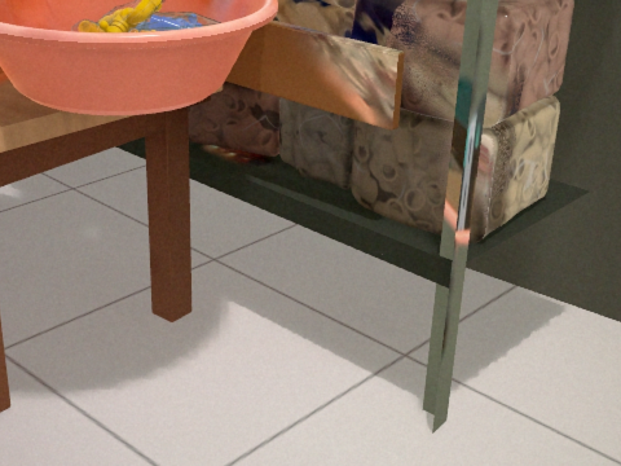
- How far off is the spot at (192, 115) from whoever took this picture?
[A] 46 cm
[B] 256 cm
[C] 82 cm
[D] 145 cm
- D
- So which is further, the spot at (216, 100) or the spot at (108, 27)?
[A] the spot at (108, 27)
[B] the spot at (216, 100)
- B
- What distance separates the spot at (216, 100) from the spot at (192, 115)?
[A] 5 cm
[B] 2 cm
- A
